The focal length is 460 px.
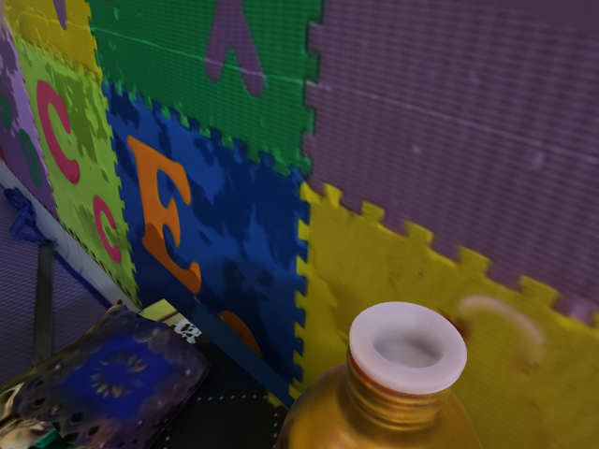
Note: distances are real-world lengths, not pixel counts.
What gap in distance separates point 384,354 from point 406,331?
0.034 feet

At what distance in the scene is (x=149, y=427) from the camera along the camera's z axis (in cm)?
30.1

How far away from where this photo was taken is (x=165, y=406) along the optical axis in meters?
0.31

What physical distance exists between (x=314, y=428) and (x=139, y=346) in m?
0.23

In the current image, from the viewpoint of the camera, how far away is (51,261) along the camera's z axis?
88.0 cm

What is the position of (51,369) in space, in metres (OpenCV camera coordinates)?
(-0.169, 0.100, 0.314)

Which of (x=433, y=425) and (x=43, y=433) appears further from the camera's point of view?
(x=43, y=433)

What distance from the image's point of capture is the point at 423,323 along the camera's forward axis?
0.464 feet

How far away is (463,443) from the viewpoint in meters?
0.14

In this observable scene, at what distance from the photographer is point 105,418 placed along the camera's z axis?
295mm

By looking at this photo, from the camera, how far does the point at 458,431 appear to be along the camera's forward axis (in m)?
0.14

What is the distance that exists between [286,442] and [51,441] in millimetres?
210

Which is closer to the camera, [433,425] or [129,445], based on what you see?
[433,425]

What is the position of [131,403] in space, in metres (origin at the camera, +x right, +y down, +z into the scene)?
(-0.112, 0.120, 0.307)

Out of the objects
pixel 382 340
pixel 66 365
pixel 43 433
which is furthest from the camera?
pixel 66 365

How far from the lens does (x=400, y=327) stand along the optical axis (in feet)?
0.48

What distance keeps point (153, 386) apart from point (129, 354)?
30 millimetres

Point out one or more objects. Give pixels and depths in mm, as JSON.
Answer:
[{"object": "ruler", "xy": [43, 311], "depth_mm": 766}, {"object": "blue strap", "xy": [25, 215], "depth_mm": 996}]
